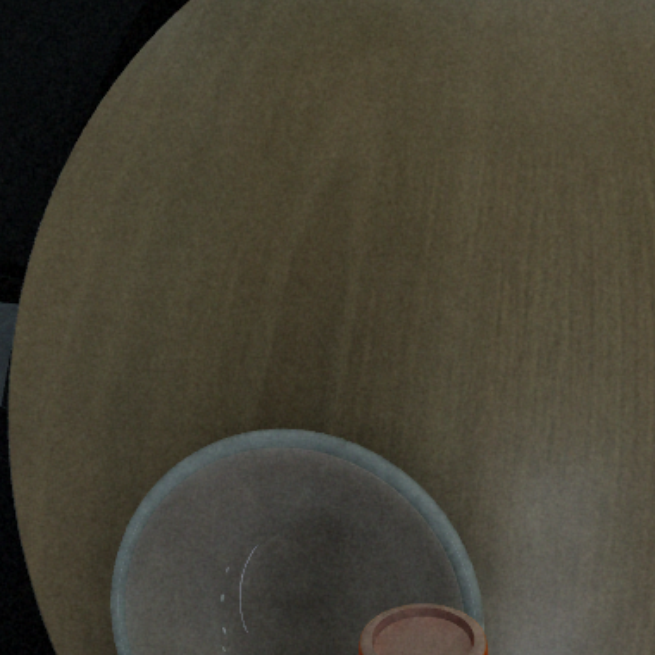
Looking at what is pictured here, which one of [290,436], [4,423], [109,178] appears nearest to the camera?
[290,436]

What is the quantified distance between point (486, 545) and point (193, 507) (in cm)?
12.0

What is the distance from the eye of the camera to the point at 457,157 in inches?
10.39

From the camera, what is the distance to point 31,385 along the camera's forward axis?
27.4 cm

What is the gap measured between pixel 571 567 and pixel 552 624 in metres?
0.026

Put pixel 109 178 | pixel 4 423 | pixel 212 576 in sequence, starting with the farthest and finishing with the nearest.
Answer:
pixel 4 423 > pixel 109 178 > pixel 212 576

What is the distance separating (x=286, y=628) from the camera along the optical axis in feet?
0.656

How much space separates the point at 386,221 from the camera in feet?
0.849

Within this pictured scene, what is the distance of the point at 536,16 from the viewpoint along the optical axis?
0.958 ft

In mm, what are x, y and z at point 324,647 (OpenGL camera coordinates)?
(-5, -130, -194)

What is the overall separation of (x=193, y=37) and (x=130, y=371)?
233 millimetres

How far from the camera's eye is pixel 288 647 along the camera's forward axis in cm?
19.7

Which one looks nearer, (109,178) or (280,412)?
(280,412)

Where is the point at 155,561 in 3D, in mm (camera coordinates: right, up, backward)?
(-68, -83, -184)

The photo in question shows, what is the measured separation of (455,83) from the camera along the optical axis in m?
0.281

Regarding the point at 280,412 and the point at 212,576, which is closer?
the point at 212,576

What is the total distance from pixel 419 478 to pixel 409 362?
1.99 inches

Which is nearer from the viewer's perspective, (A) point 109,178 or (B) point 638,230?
(B) point 638,230

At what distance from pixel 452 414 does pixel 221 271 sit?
132mm

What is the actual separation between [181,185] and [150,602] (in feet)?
0.696

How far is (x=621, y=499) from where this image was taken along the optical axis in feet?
0.647

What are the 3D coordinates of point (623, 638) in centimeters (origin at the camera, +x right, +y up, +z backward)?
(12.5, -13.0, -17.7)

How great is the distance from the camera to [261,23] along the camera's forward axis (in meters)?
0.327
